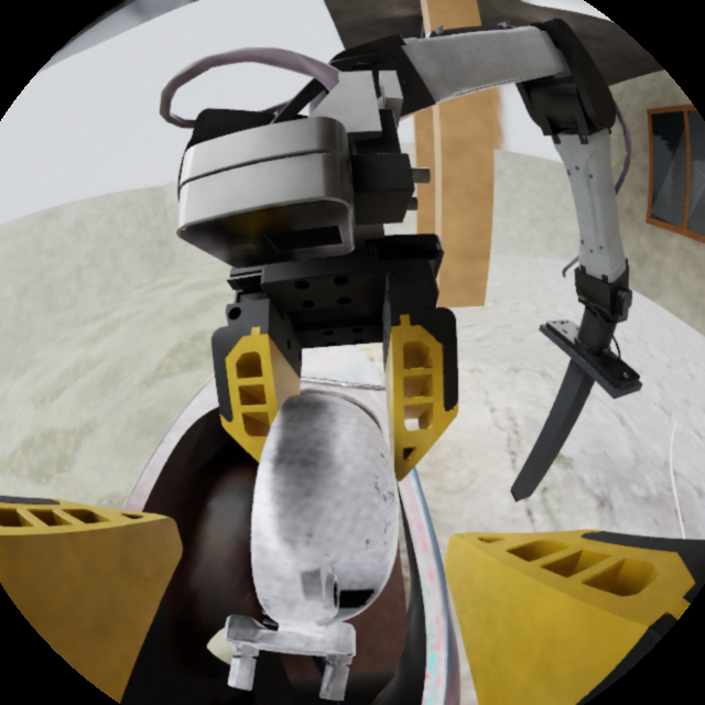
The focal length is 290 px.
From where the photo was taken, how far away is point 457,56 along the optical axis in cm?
12.0

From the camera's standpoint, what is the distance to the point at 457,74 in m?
0.128

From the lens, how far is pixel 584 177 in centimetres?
20.8

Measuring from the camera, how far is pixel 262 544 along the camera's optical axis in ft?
0.194

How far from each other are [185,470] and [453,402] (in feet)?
1.010

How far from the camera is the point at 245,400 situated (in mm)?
112

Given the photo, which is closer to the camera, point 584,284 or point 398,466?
point 398,466

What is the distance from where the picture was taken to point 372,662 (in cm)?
24.5

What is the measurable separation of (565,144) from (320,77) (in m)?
0.312

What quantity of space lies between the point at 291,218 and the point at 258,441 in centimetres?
8.4

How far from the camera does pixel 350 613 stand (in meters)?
0.065

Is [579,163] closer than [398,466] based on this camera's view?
No

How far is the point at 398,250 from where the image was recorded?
0.120 meters

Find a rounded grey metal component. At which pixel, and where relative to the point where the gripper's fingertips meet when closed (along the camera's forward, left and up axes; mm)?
(349, 468), offset (13, -13, 22)

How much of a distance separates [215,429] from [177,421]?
99mm

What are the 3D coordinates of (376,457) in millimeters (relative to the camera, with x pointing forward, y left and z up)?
(87, -7, -33)

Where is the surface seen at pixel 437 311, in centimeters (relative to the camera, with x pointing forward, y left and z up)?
(10.6, -3.2, 1.6)

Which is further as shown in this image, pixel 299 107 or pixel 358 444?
pixel 299 107
